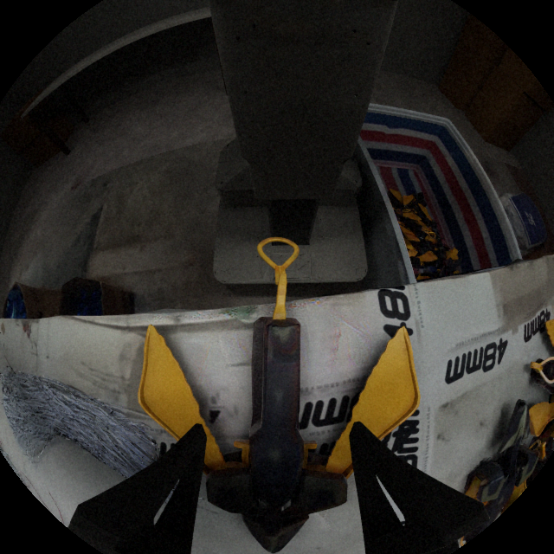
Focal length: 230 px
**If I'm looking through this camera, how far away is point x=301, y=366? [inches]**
6.0

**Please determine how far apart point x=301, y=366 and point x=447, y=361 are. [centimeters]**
13.2

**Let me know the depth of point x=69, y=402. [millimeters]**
128

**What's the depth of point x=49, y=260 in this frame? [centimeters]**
100.6

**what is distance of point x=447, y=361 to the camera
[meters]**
0.148

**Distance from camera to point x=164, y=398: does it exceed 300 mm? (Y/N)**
N

